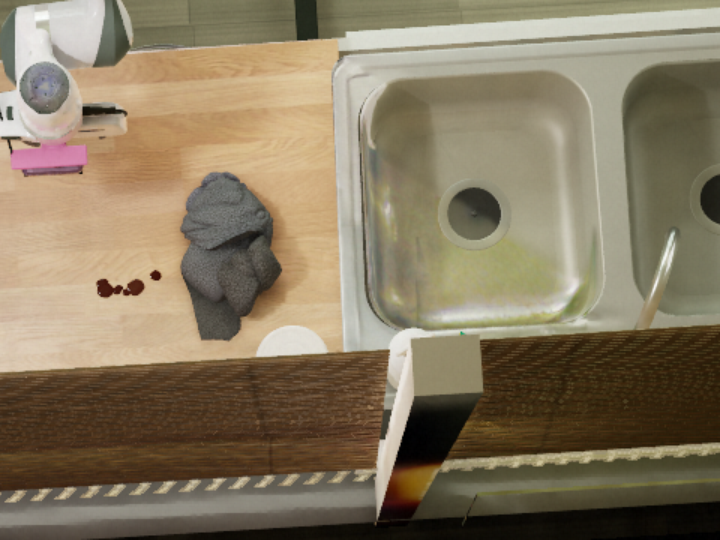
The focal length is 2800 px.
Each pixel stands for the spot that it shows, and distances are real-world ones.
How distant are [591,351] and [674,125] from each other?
1.45m

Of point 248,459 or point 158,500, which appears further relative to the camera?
point 158,500

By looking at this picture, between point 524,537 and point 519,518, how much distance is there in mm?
36

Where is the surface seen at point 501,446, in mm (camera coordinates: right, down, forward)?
(196, 243, 3869)

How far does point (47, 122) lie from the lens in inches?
151.95

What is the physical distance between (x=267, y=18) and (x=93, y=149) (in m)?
1.04

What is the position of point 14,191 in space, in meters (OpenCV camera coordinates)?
(-0.521, -0.119, 4.224)

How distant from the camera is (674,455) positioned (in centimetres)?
428.1

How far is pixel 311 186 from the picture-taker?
4228 millimetres

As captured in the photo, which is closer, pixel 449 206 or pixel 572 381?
pixel 572 381

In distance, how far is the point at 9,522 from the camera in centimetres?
425.6

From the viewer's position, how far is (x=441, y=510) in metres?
4.26

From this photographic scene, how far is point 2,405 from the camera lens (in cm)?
312.0

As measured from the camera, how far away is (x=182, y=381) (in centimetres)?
302.5

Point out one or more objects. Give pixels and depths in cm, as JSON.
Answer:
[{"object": "sink drain", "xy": [474, 212], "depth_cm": 436.6}, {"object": "dark grey cloth", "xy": [231, 290], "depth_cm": 415.0}]

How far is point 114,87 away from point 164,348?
40.8 cm

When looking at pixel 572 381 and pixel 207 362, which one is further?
pixel 572 381

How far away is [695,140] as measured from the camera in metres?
4.40
